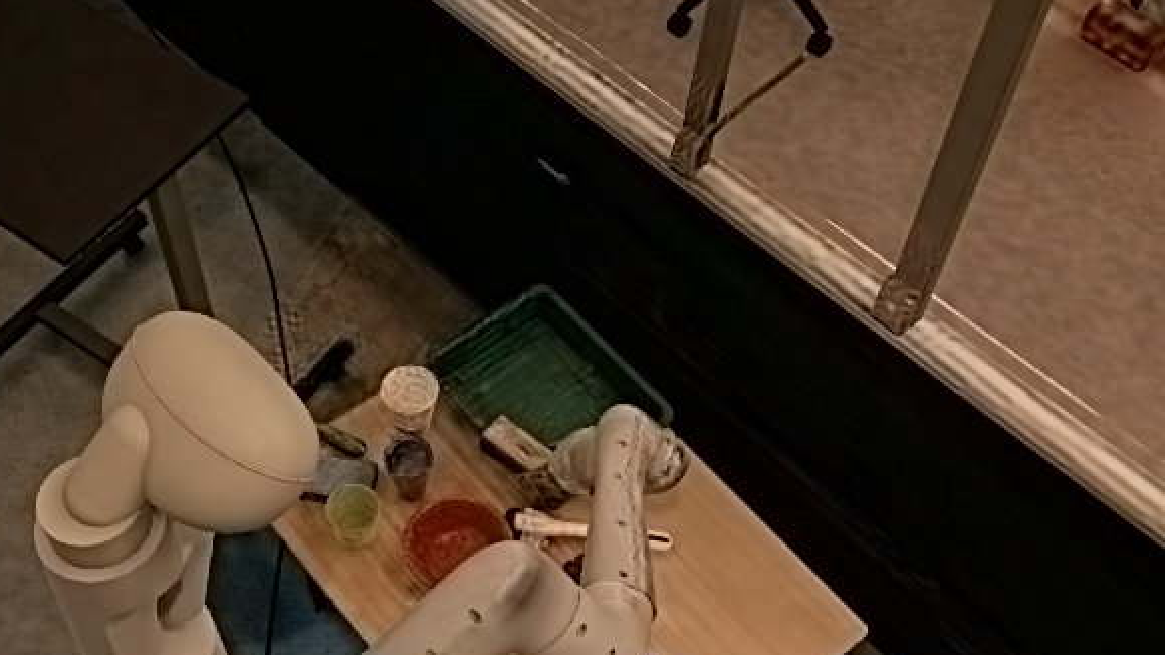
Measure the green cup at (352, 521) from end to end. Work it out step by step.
Real span ≈ 10.1 cm
Opposite edges: (352, 484), (352, 550)
Span in the image = 550 − 484 = 66 px
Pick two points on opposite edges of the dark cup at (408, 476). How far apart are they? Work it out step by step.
Real span ≈ 10.5 cm
Opposite edges: (408, 435), (408, 502)
Span in the image = 502 − 435 = 67 px
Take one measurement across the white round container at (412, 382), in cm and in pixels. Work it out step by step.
Real span ≈ 8.2 cm
Opposite edges: (384, 400), (435, 400)
Span in the image = 435 − 384 = 51 px
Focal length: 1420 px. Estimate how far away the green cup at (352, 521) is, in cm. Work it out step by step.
Distance from the camera = focal length × real span / span in the image = 1420 × 10.1 / 66 = 217.3 cm
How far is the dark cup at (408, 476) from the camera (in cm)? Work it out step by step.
Distance from the camera = focal length × real span / span in the image = 1420 × 10.5 / 67 = 222.5 cm
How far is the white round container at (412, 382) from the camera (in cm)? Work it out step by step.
Distance from the camera = focal length × real span / span in the image = 1420 × 8.2 / 51 = 228.3 cm
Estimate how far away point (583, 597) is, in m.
1.543
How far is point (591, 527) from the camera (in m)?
1.715
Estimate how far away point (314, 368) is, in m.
2.781
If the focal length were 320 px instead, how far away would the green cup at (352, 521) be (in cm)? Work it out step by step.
Distance from the camera = focal length × real span / span in the image = 320 × 10.1 / 66 = 49.0 cm
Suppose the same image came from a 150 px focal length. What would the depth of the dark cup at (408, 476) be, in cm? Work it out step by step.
Distance from the camera = focal length × real span / span in the image = 150 × 10.5 / 67 = 23.5 cm
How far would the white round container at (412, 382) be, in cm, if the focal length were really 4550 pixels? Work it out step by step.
Distance from the camera = focal length × real span / span in the image = 4550 × 8.2 / 51 = 731.6 cm
